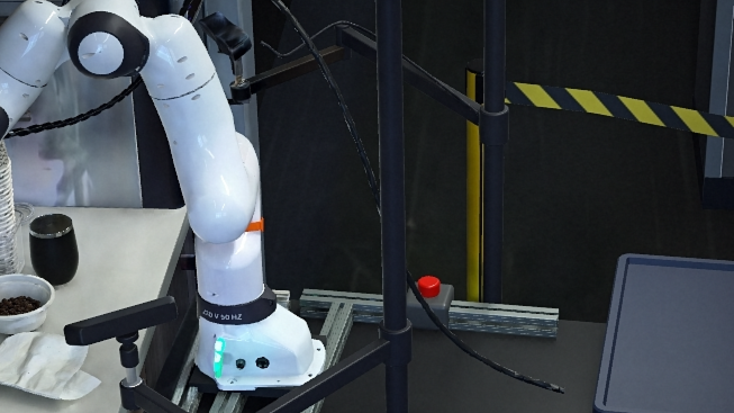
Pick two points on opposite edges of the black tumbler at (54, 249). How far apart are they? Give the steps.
Actual span: about 8.7 cm
Edge pixels: (30, 249), (78, 249)
Span in the image = 78 - 30 = 48 px
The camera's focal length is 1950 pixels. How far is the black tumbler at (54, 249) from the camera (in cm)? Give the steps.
Depth = focal length * actual span / span in the image = 1950 * 8.7 / 48 = 353.4 cm
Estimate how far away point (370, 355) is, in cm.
284.6
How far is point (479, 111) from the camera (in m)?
3.279
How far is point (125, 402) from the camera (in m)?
2.849
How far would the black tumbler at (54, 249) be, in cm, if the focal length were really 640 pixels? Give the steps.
Depth = focal length * actual span / span in the image = 640 * 8.7 / 48 = 116.0 cm
